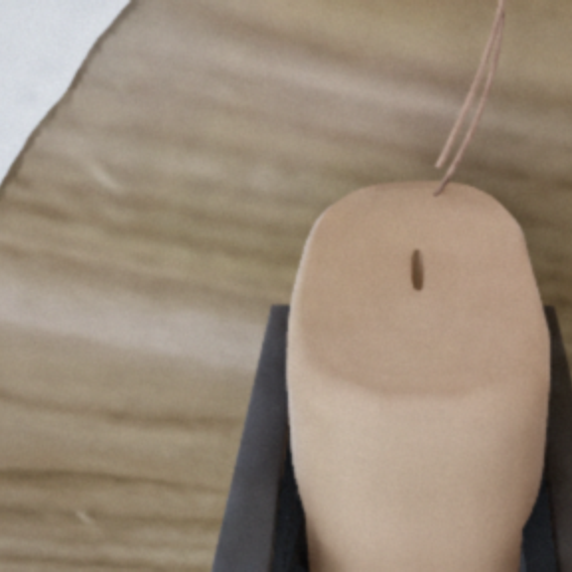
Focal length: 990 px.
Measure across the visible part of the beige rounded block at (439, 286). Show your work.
Actual span ≈ 2.8 cm
Opposite edges: (293, 286), (535, 286)
Span in the image = 535 - 293 = 242 px
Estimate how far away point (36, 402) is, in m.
0.187
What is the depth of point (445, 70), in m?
0.169
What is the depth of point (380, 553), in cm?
9.8
